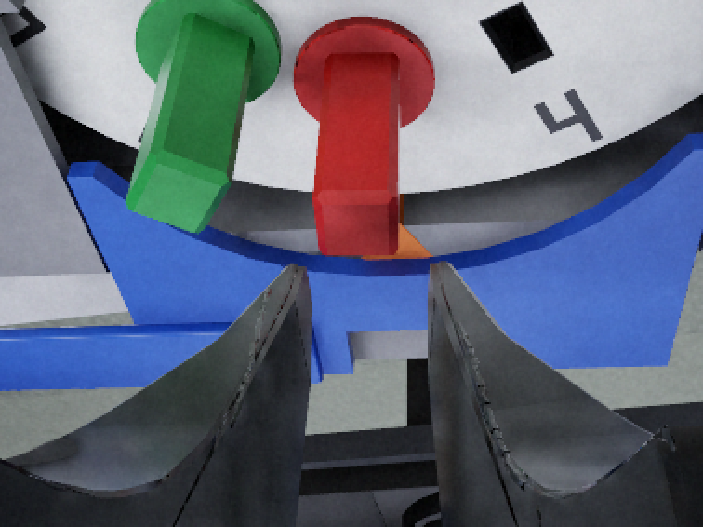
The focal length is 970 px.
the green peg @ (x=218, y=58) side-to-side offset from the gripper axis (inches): left 1.0
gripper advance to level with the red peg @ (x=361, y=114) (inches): 1.0
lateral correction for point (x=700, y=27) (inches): right 2.2
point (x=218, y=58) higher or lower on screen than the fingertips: higher
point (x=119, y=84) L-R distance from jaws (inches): left 1.8
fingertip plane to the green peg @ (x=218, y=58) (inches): 1.3
